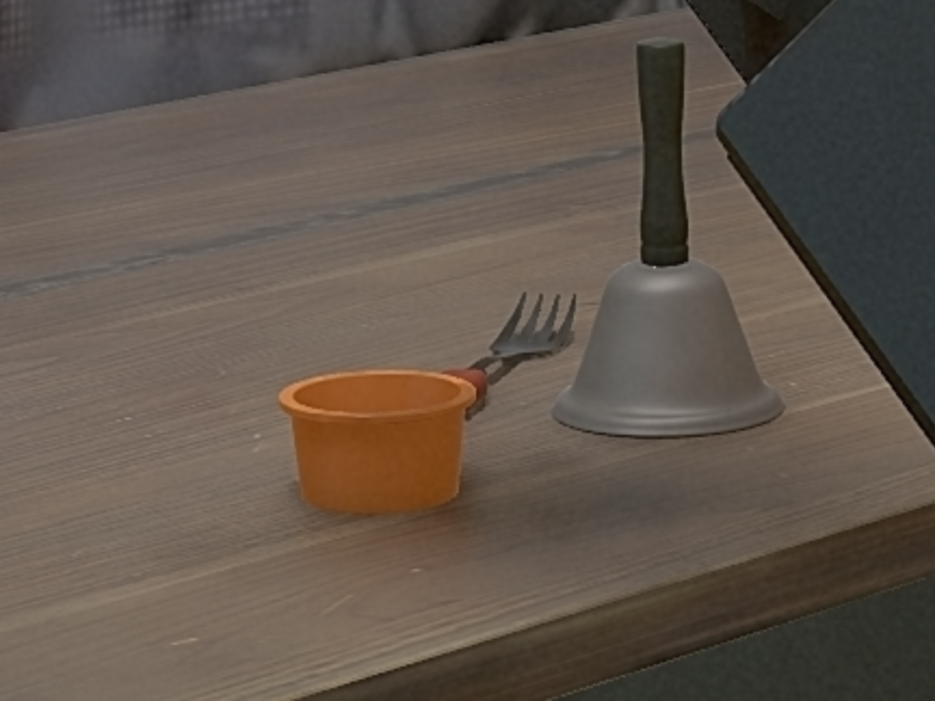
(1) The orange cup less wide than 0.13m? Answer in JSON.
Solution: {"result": true}
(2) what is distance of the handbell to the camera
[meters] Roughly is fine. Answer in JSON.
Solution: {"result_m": 1.6}
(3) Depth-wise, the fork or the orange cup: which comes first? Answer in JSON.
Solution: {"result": "orange cup"}
